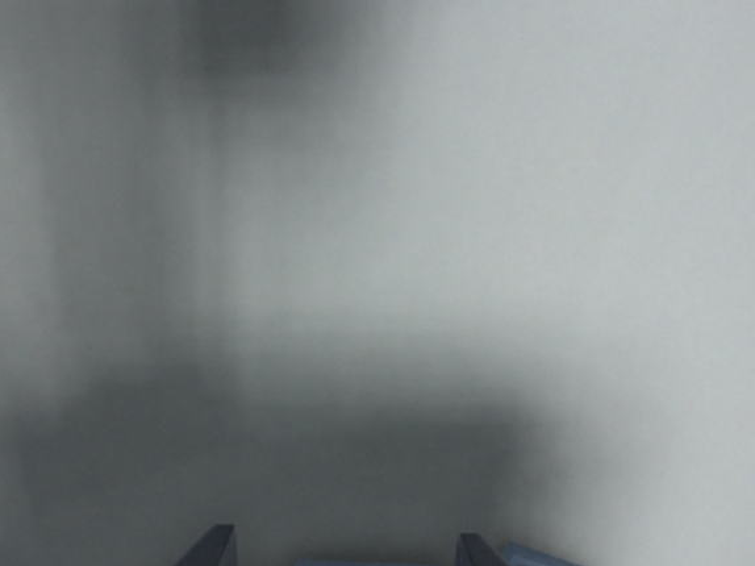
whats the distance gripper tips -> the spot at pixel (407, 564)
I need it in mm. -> 23 mm
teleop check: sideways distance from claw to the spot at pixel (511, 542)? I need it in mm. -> right 26 mm
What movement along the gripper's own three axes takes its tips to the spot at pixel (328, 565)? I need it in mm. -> left 3 mm; down 14 mm; forward 14 mm
